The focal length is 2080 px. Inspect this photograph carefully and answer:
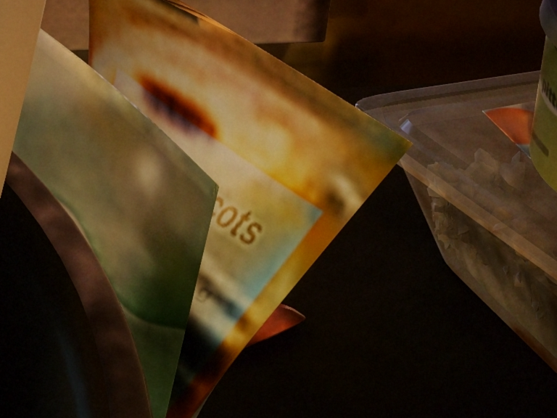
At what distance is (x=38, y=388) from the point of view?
29.8cm

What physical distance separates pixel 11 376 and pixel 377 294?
1.533 feet

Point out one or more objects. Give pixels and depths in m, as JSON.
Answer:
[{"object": "clear plastic food container", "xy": [473, 252], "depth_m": 0.754}]

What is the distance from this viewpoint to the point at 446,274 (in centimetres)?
78.5

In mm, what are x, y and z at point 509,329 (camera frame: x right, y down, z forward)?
(84, 44, 760)

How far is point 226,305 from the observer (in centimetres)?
55.4

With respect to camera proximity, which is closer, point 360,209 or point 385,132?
point 385,132

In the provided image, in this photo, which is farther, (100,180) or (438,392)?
(438,392)

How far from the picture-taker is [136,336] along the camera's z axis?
0.492 m

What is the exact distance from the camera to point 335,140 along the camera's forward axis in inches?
20.60

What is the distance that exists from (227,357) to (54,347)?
26.8cm

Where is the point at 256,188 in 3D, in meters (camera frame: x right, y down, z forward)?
(-0.006, -0.005, 0.544)

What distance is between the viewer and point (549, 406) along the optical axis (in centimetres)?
72.6

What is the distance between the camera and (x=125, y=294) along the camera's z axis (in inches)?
19.43

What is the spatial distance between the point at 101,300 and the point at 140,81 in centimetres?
28.6

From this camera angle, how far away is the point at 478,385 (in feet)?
2.398

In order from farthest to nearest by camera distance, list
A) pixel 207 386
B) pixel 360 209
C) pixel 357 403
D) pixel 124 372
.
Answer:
1. pixel 360 209
2. pixel 357 403
3. pixel 207 386
4. pixel 124 372

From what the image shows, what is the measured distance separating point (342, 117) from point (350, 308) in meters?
0.247
